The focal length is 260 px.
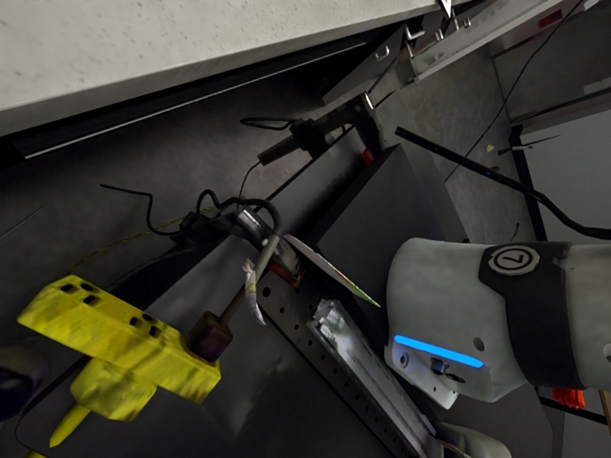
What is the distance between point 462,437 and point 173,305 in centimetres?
41.5

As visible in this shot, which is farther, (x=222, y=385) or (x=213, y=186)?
(x=213, y=186)

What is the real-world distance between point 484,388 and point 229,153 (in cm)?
110.4

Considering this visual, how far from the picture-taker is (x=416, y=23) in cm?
69.7

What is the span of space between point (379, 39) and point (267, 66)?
0.419 m

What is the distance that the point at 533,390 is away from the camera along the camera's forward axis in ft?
2.549

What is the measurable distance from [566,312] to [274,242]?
211 millimetres

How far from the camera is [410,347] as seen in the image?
0.280 m

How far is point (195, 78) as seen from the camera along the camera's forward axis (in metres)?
0.209

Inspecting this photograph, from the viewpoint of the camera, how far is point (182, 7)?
0.183 meters

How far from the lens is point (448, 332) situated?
237mm

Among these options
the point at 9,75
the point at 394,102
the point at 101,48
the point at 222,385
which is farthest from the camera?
the point at 394,102

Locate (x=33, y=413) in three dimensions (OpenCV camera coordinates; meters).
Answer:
(-0.159, 0.108, 0.155)

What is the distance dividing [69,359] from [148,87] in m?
0.937

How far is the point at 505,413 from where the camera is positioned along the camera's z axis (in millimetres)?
622

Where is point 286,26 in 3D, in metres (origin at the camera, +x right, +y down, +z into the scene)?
(-0.018, -0.184, 0.240)

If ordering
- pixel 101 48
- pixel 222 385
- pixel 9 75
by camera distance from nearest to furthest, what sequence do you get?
pixel 9 75 < pixel 101 48 < pixel 222 385

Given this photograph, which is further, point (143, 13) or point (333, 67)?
point (333, 67)

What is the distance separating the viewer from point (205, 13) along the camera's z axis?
193 mm

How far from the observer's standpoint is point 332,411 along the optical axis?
11.64 inches

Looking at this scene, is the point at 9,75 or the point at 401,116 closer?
the point at 9,75

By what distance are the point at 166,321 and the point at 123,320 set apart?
0.162 feet

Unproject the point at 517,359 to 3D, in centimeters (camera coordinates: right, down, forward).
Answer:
(16.8, 10.3, 20.8)
